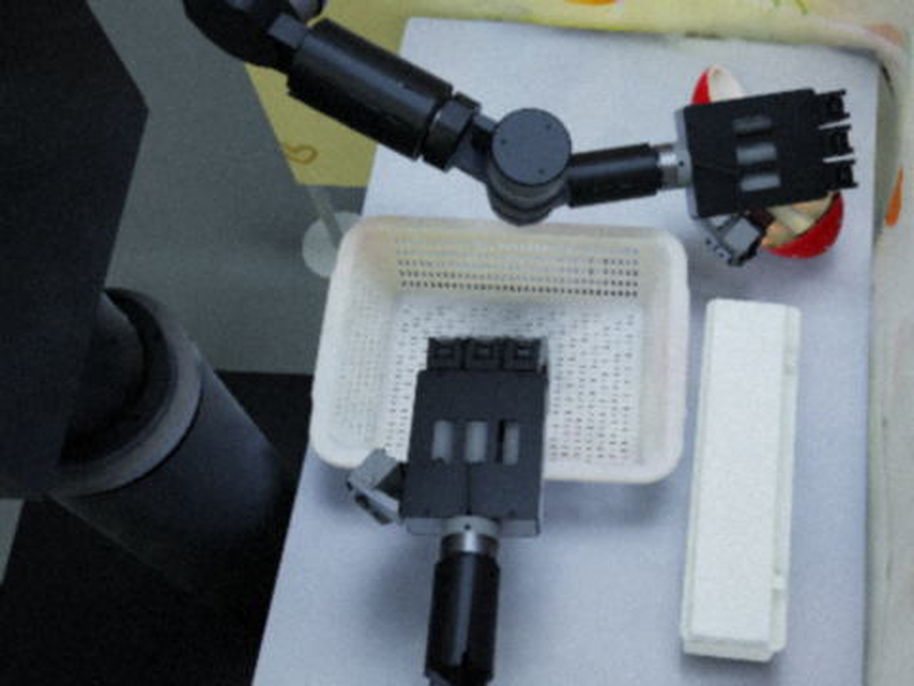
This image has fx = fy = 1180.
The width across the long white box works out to 93 mm.
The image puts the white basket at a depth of 1145 mm.
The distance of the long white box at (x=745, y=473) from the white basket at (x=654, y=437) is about 100 mm.
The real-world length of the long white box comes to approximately 343 mm.
